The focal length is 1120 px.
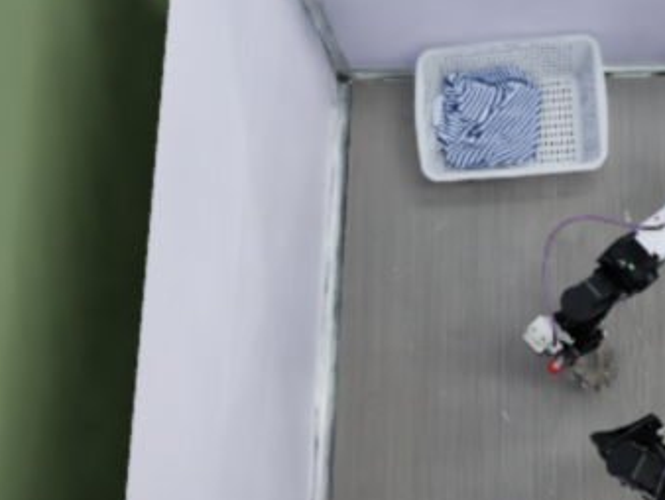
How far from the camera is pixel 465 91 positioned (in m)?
2.16

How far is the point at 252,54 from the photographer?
5.658 feet

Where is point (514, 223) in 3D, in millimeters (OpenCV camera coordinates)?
(352, -51, 2161)

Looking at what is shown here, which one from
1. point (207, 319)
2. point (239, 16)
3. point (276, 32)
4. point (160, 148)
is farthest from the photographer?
point (276, 32)

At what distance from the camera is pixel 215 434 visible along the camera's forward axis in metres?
1.55

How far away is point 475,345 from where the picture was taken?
6.961 ft

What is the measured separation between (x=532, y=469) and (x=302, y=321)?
505 millimetres

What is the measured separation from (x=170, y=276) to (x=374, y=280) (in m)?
0.87

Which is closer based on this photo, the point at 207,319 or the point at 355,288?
the point at 207,319

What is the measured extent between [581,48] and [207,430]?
42.88 inches

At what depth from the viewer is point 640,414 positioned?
80.04 inches

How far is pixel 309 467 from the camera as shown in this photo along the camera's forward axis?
2.15m

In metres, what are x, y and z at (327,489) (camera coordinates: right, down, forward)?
(-0.010, 0.459, 2.142)

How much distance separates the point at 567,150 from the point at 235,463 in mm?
948

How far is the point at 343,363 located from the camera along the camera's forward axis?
7.100 ft

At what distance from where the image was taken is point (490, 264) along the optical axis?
2.15m

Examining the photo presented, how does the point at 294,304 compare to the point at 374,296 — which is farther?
the point at 374,296
